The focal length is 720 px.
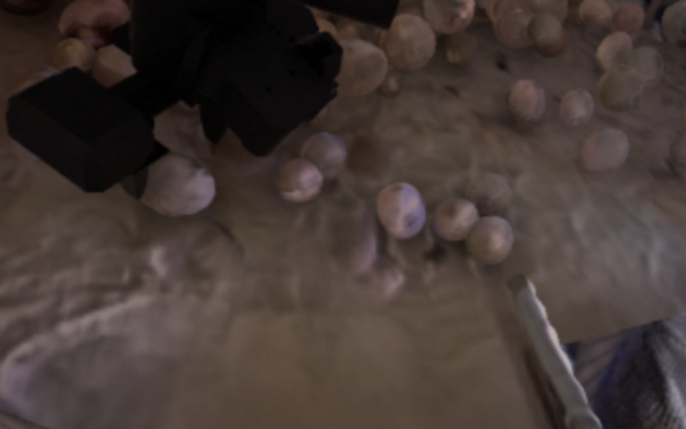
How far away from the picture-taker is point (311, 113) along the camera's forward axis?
0.390 m

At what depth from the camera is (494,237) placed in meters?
0.511

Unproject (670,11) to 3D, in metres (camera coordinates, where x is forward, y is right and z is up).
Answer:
(0.710, 0.338, 0.211)

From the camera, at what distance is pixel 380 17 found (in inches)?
13.76

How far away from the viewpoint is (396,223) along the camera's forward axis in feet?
1.666

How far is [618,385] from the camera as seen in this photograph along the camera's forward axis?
1.485 ft

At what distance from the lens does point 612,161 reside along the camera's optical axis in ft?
1.942

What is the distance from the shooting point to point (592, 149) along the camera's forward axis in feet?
1.953

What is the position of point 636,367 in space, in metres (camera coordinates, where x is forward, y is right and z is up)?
(0.454, 0.192, -0.100)

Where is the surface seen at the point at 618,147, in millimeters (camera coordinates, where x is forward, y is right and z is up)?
(592, 235, 57)

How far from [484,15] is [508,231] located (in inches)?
11.05

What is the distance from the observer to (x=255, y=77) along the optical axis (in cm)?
38.1

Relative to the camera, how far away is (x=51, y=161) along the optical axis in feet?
1.232
